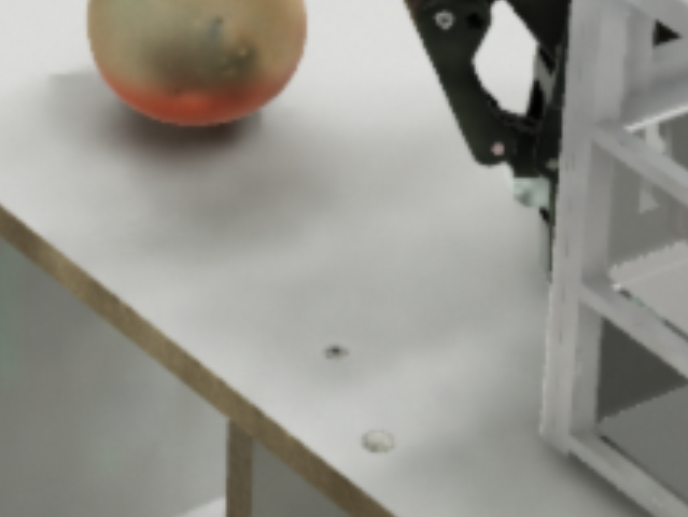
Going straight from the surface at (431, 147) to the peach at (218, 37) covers 9 centimetres.
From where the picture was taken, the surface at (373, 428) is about 121 centimetres away.
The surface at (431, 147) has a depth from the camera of 136 centimetres.
